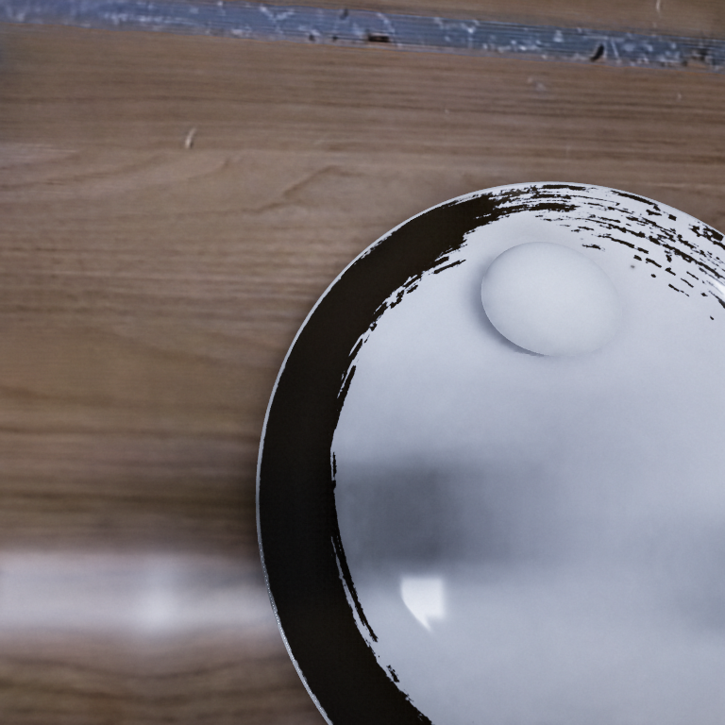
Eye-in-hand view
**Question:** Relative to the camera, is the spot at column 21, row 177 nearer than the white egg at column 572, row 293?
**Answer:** No

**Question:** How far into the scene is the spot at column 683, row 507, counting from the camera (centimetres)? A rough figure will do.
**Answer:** 24

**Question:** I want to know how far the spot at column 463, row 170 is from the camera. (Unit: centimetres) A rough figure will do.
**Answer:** 27

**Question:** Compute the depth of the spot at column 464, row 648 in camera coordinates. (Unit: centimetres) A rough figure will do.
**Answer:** 22

